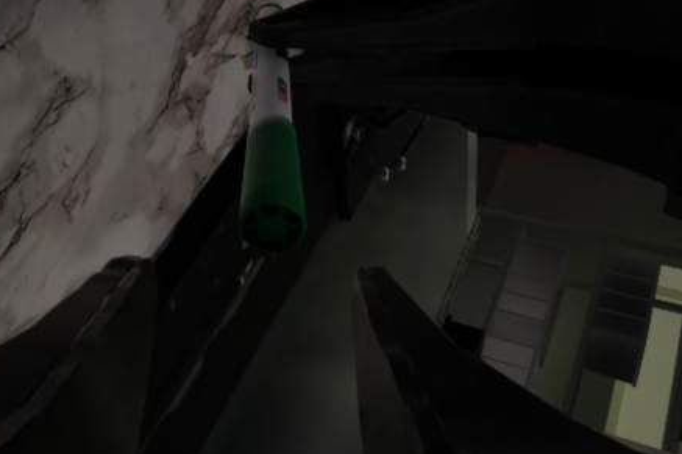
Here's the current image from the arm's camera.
Would the green cylinder remain out ahead of the end effector after it moves 7.8 mm forward? Yes or no?
=> yes
